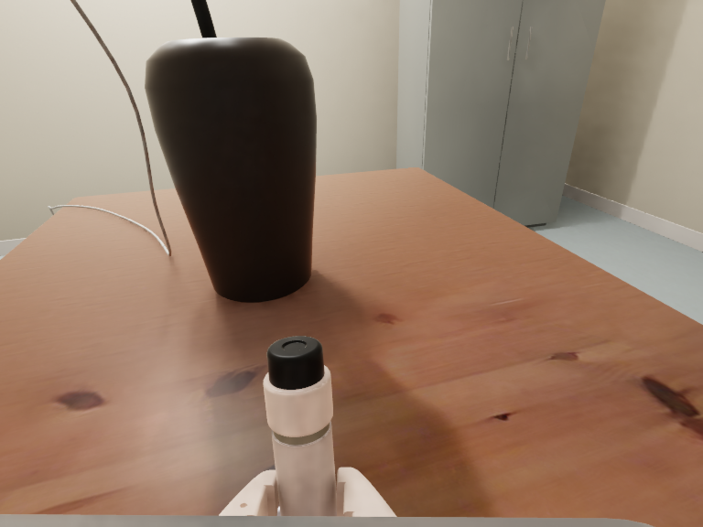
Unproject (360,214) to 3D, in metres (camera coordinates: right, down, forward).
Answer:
(0.015, -0.085, 0.677)

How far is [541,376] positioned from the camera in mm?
323

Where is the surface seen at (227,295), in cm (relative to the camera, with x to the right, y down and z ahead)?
(-13.9, 3.5, 43.5)

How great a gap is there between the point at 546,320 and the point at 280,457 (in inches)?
14.31

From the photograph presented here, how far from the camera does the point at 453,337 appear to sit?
14.66 inches

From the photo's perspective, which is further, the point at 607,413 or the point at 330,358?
the point at 330,358

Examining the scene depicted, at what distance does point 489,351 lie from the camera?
1.156ft

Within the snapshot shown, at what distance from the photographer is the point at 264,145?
1.131ft

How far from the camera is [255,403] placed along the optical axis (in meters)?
0.307

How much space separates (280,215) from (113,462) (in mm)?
239

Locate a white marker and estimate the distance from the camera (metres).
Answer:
(292, 422), 0.092 metres

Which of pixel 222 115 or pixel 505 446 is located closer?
pixel 505 446

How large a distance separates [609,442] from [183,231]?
605 millimetres

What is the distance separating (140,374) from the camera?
13.41 inches

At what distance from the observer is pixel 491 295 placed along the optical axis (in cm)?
43.6

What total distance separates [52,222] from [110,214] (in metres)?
0.091

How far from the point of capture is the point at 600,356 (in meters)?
0.342

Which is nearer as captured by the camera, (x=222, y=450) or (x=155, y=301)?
(x=222, y=450)
